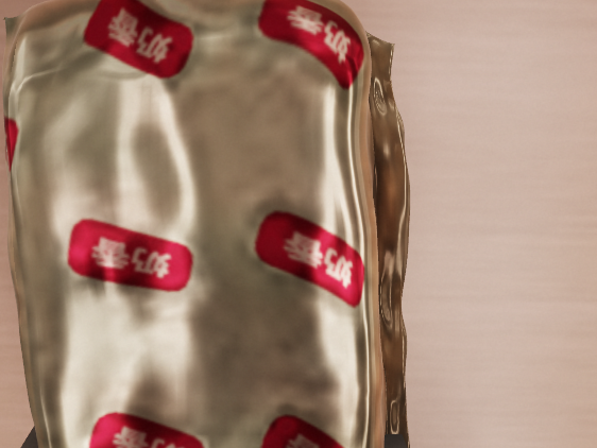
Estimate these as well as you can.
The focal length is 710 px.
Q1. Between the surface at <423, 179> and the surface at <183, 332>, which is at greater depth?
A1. It's the surface at <423, 179>.

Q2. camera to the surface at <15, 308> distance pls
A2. The depth is 0.225 m.

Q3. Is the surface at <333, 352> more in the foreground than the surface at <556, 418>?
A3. yes

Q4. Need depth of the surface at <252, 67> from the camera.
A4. 0.105 m from the camera.

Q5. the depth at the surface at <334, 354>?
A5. 0.116 m.

